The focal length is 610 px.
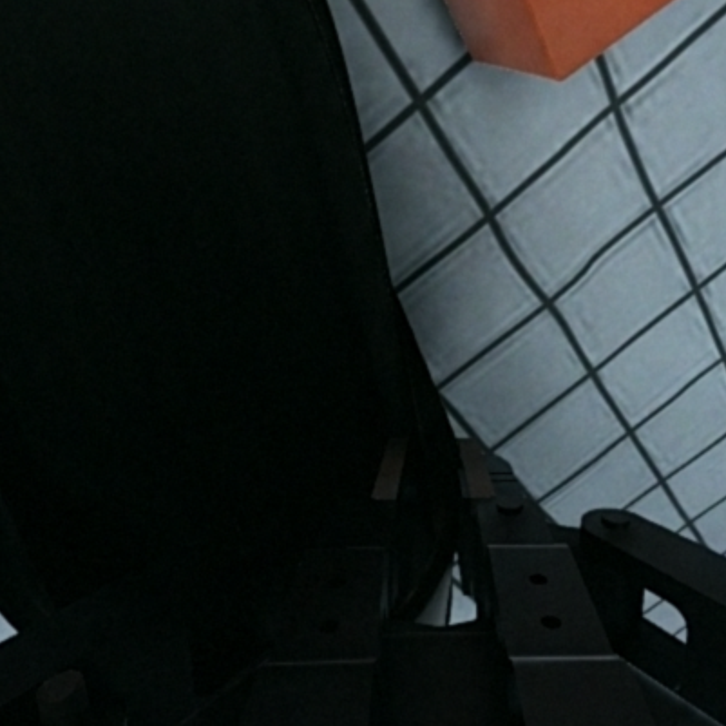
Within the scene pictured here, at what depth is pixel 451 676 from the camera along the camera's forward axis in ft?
0.238

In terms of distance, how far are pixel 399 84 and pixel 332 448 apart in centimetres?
9.5

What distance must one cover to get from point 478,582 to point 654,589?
0.033 meters

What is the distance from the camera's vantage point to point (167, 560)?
101mm

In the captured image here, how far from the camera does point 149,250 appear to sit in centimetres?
13.1

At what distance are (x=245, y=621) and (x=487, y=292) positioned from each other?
4.66 inches

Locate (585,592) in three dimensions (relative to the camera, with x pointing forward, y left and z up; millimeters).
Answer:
(77, -29, -30)

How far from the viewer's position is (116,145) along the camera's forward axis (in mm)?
120

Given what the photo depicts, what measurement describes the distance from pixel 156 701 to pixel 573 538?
7.2cm

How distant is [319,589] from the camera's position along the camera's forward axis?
0.269 ft

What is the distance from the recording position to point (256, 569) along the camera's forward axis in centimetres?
10.3

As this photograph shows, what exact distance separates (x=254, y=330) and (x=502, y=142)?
8.5cm

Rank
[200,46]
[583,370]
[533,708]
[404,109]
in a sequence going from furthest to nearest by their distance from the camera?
[583,370]
[404,109]
[200,46]
[533,708]

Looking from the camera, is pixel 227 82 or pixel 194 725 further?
pixel 227 82

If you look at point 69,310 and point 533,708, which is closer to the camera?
point 533,708

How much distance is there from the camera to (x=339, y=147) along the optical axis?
11.7 centimetres

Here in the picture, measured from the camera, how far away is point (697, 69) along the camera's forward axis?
16.7 centimetres

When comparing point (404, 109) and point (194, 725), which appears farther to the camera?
point (404, 109)

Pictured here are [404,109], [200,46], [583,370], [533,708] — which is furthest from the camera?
[583,370]

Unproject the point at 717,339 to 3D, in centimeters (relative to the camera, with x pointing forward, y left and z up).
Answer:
(21.8, -13.4, 0.9)

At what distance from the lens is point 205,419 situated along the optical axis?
0.155 metres

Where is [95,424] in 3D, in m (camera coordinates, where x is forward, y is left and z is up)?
(0.149, 0.061, -0.014)

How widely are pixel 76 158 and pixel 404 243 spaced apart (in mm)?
84
